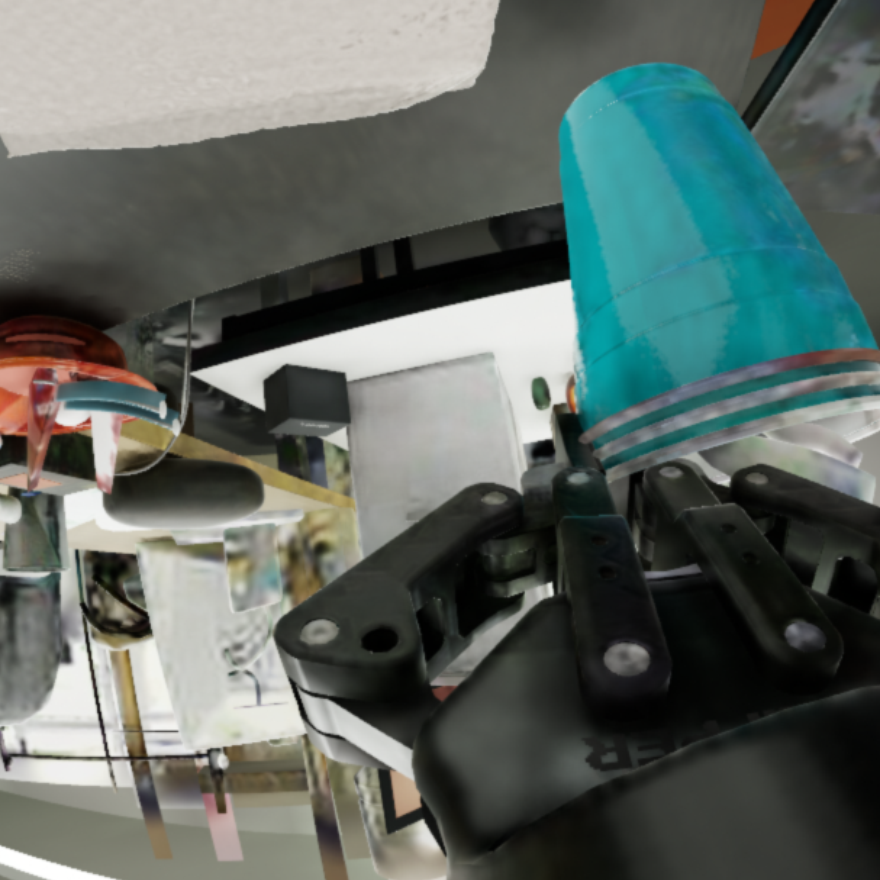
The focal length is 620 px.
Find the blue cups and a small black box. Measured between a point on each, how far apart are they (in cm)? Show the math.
Blue cups: at (753, 376), depth ≈ 11.8 cm
Small black box: at (309, 396), depth ≈ 74.4 cm
Offset in the image plane ≈ 28.3 cm
Depth offset = 74.4 - 11.8 = 62.6 cm
Distance = sqrt(offset in the image plane^2 + depth offset^2) = sqrt(28.3^2 + 62.6^2) = 68.7 cm
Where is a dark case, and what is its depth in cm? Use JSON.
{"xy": [160, 489], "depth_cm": 59.9}
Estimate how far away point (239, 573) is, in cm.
110.3
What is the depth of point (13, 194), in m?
0.227
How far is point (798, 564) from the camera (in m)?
0.123
